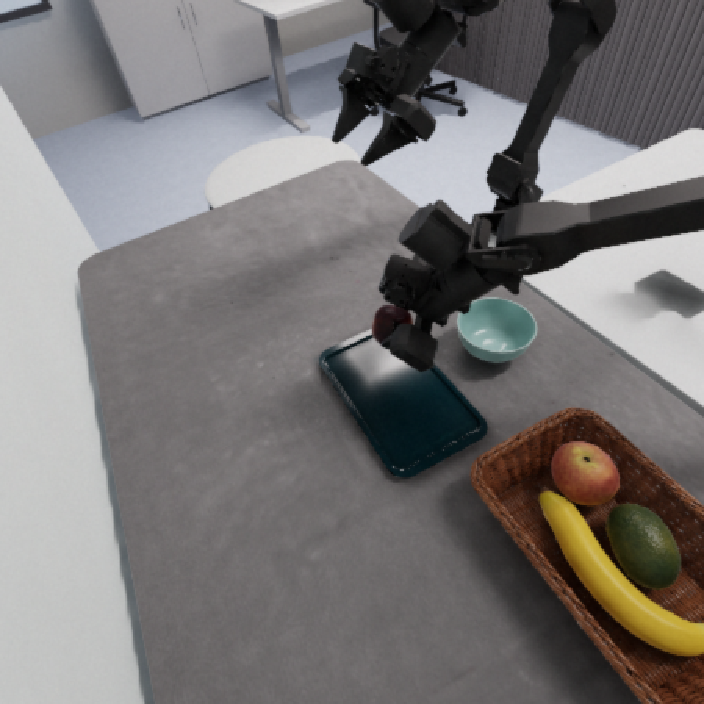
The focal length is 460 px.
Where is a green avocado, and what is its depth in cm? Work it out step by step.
Position in the image: (660, 560)
Edges: (618, 558), (670, 532)
Size in the image = √((670 − 618)² + (558 − 532)²) = 58 px
Actual size ≈ 6.1 cm
Distance = focal length × actual size ÷ size in the image = 460 × 6.1 ÷ 58 = 48.4 cm
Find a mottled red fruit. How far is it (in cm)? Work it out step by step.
Position in the image: (596, 485)
Edges: (564, 494), (605, 453)
Size in the image = √((605 − 564)² + (494 − 453)²) = 58 px
Actual size ≈ 6.9 cm
Distance = focal length × actual size ÷ size in the image = 460 × 6.9 ÷ 58 = 54.7 cm
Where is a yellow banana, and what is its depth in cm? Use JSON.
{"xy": [581, 557], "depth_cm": 50.2}
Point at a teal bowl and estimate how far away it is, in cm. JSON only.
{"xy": [490, 337], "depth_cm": 77.9}
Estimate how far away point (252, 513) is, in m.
0.640
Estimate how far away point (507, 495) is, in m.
0.595
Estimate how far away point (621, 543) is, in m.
0.499
